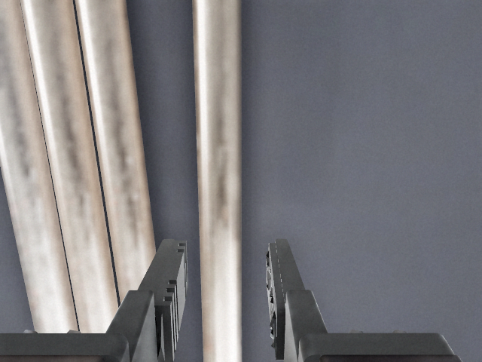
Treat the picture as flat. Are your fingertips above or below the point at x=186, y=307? above
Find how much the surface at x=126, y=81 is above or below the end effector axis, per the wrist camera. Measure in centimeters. up: 5.5
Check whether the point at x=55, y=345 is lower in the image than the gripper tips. yes
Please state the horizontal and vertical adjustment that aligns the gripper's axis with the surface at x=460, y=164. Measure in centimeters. right: 7.7 and up: 2.7
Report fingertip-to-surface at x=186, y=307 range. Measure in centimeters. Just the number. 3.7
